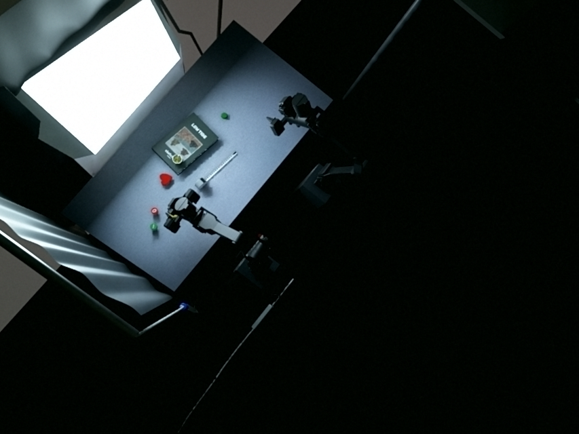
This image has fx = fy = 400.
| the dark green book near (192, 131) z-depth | 1.75 m |
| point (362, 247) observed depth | 2.67 m |
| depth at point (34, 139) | 1.27 m |
